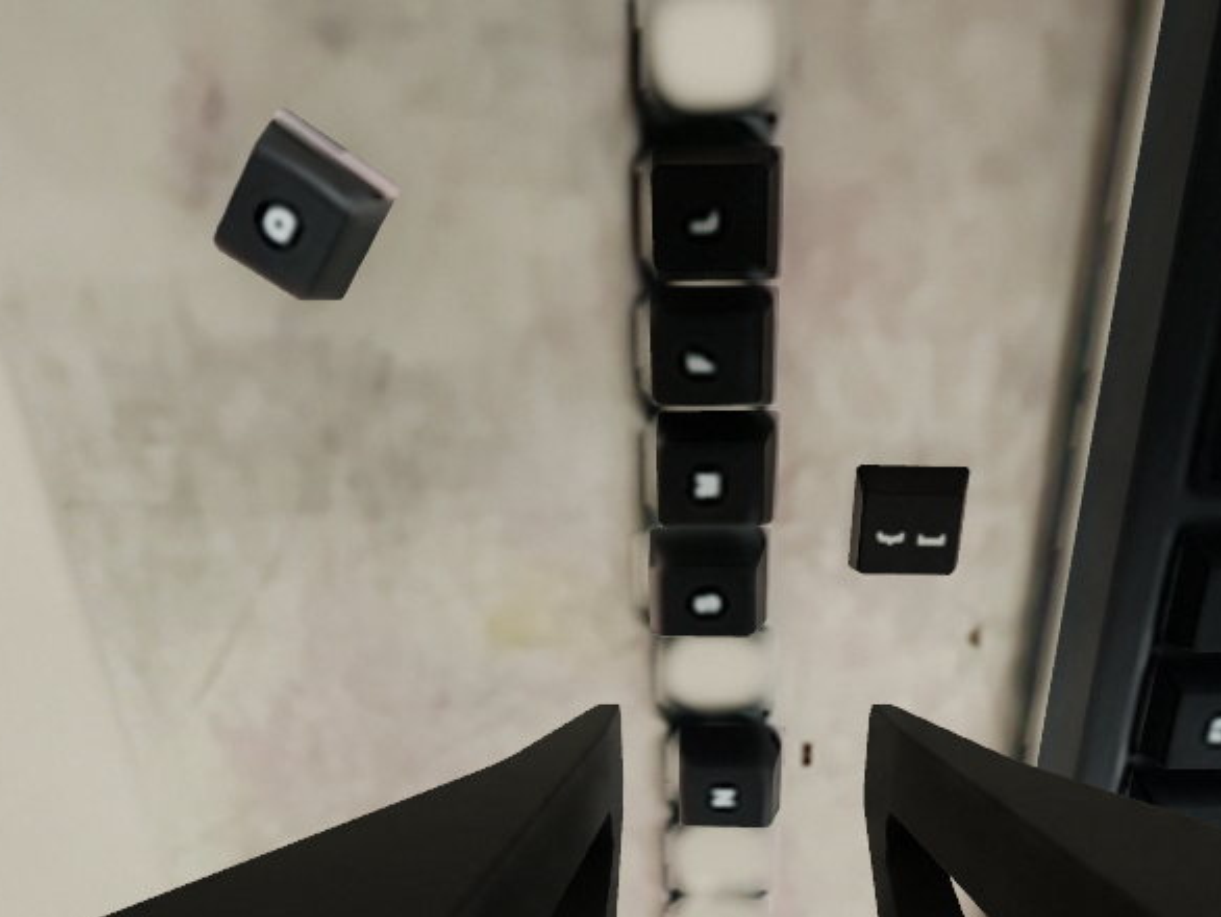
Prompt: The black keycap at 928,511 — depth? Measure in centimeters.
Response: 15 cm

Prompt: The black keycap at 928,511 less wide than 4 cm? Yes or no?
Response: Yes

